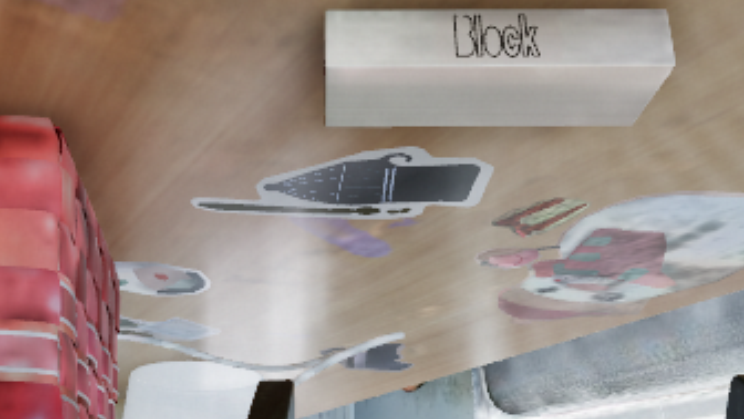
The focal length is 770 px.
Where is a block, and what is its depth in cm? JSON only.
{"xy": [388, 83], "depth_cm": 17.0}
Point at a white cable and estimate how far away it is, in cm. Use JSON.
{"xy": [297, 366], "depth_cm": 41.8}
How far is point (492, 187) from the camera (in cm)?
25.1
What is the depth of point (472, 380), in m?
1.801
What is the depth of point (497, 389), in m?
1.550
